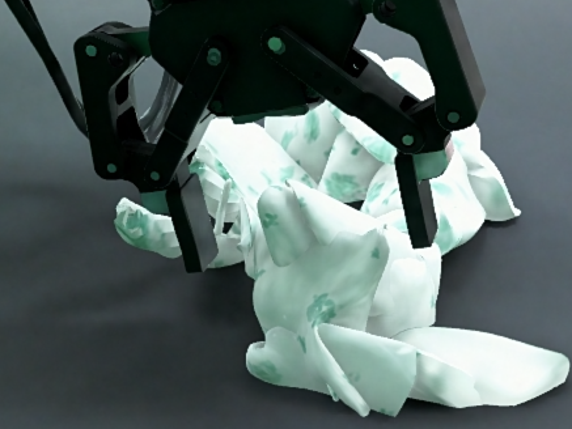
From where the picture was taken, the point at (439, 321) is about 469 millimetres away.
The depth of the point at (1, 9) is 813 millimetres.
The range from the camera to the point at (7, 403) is 447 millimetres.
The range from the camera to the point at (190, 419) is 430 millimetres.
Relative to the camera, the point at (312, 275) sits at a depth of 442 millimetres.
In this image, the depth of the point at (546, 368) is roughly 424 millimetres.
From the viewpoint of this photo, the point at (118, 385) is 451 millimetres away.
